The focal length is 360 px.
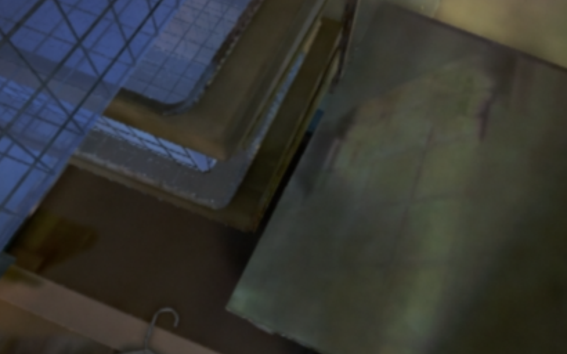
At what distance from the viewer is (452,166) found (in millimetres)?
493

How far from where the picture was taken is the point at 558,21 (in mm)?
553

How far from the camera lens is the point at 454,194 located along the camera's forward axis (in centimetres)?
47.4

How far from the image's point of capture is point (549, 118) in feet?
1.740

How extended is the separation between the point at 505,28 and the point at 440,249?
1.354 feet

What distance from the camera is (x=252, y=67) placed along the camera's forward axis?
1.123 feet

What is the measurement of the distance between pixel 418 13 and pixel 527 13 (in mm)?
167

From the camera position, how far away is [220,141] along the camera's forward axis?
307mm

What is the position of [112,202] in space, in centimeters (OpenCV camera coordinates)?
(-46.1, 7.5, 101.9)

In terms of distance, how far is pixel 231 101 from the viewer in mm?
325

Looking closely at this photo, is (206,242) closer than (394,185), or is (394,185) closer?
(394,185)

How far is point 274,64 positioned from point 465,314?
35.8 cm

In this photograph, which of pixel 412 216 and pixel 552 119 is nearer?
pixel 412 216

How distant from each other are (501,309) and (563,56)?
0.456 m

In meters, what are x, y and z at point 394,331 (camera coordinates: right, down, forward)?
(0.130, 0.181, 0.397)

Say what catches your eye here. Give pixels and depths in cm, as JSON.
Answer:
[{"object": "side table", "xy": [481, 299], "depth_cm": 41.2}]

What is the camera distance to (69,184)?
41.05 inches

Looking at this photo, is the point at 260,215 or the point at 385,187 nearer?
the point at 385,187
